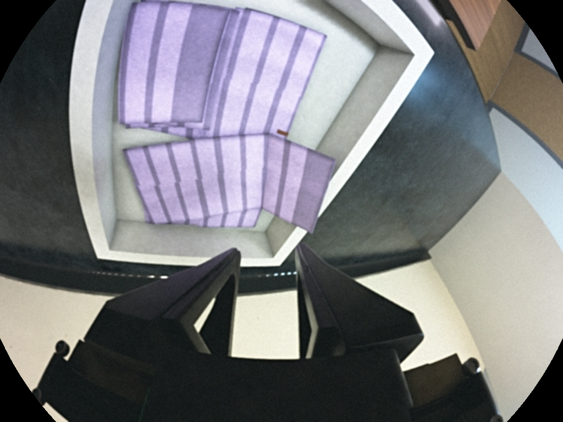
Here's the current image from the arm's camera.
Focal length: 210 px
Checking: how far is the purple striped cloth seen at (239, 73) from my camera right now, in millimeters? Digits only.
160
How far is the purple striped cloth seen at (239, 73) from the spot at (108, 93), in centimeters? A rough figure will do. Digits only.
12
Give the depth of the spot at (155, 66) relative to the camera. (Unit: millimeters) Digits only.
122
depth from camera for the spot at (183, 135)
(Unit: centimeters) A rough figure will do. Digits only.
19
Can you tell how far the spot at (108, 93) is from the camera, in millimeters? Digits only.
118
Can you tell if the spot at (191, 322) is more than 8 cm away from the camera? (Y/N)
N
